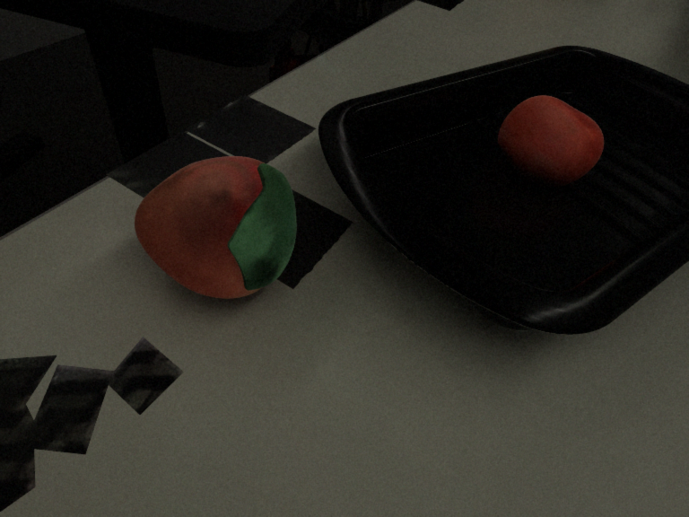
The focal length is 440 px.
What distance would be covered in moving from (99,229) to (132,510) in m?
0.114

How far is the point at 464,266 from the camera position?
15.3cm

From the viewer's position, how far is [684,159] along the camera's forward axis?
27.5 centimetres

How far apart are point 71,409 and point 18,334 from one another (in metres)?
0.037

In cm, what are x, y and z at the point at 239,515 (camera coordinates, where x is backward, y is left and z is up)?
(-12.4, 2.9, -7.2)

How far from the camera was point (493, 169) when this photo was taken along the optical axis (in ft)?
0.803

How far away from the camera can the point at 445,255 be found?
0.156 m

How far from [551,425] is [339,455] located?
0.074 metres

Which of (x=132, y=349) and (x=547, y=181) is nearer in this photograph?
(x=132, y=349)

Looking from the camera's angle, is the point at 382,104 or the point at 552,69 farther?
the point at 552,69

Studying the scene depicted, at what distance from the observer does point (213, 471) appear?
13.1cm

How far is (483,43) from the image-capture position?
0.365 metres

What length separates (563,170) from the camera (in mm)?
218

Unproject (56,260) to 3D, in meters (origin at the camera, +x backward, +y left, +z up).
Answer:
(-0.174, 0.113, -0.001)

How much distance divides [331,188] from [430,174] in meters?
0.054

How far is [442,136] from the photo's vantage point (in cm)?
26.1

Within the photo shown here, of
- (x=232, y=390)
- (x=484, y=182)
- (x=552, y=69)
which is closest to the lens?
(x=232, y=390)

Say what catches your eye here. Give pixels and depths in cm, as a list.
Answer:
- red toy fruit [562, 135]: 21.4 cm
